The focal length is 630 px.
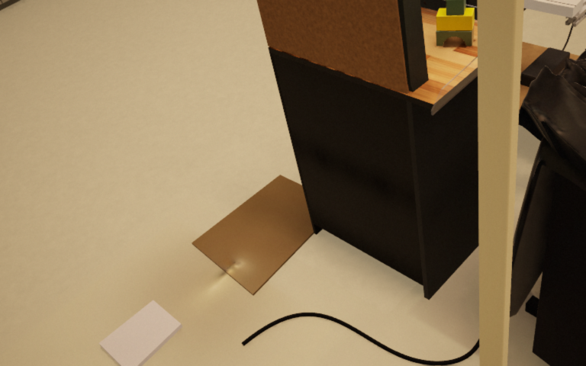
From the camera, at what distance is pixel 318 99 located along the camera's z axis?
47.58 inches

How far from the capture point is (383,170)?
119.3cm

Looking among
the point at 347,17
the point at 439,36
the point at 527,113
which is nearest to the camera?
the point at 527,113

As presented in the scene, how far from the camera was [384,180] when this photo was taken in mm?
1210

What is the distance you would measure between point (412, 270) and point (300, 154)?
349mm

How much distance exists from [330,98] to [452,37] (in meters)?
0.244

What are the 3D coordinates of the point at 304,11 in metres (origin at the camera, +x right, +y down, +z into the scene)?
(0.019, -0.297, 1.081)

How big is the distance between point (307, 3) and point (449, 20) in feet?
0.795

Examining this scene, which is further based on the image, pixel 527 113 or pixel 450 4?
pixel 450 4

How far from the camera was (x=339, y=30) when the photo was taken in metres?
1.043

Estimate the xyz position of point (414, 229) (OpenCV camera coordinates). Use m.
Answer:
(0.241, 0.093, 1.238)

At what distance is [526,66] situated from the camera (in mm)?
1635

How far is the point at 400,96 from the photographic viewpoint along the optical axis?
3.373 ft

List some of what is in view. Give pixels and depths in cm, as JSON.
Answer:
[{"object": "green arch", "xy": [468, 40], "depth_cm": 107.6}, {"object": "yellow block", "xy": [448, 23], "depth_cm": 106.6}]

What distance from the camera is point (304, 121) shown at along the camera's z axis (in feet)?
4.240

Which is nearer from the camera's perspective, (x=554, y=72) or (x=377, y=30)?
(x=377, y=30)

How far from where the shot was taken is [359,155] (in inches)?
48.18

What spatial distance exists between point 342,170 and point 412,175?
0.197m
